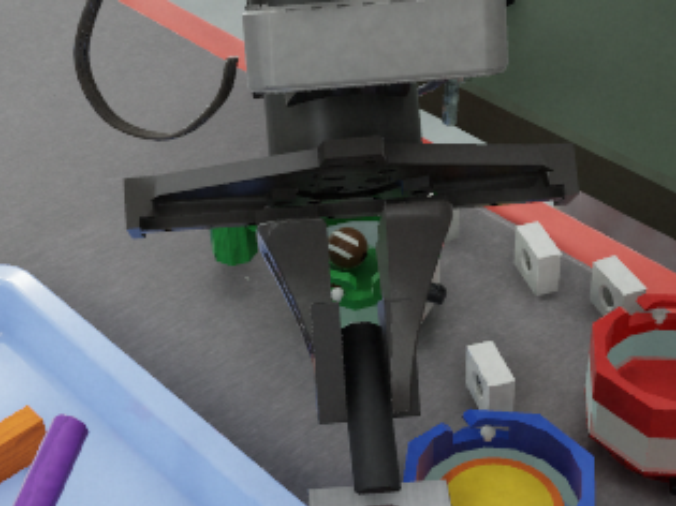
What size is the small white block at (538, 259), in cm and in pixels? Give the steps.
Real size: about 3.9 cm
Edge pixels: (517, 227), (557, 288)
Apparent size = sqrt((557 - 517)^2 + (288 - 227)^2) = 73 px
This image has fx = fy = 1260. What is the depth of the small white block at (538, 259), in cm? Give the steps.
Depth = focal length * real size / apparent size = 1260 * 3.9 / 73 = 67.3 cm
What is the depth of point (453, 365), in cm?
64.1
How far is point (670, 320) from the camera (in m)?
0.59
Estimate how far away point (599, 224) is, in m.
0.98
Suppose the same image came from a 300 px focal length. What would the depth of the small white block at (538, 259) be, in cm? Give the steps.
Depth = focal length * real size / apparent size = 300 * 3.9 / 73 = 16.0 cm
